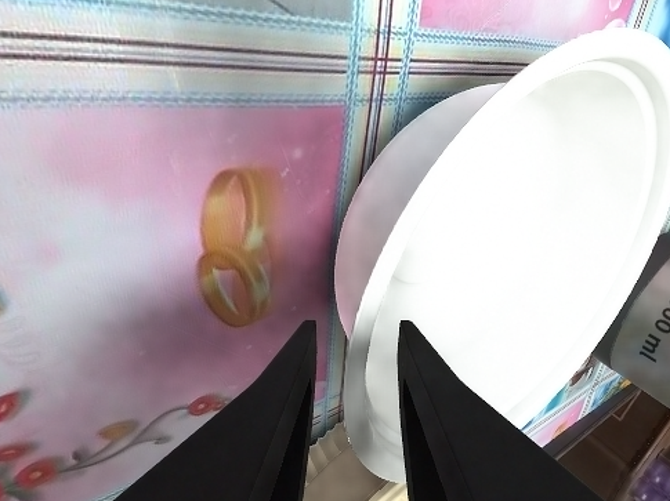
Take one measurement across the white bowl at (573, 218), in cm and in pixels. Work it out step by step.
Physical size: about 12.7 cm
Edges: (353, 450), (635, 29)
Size in the image = sqrt((635 - 353)^2 + (450 - 29)^2) = 507 px
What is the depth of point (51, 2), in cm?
8.2
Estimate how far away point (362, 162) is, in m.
0.141
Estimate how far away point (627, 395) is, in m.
0.489
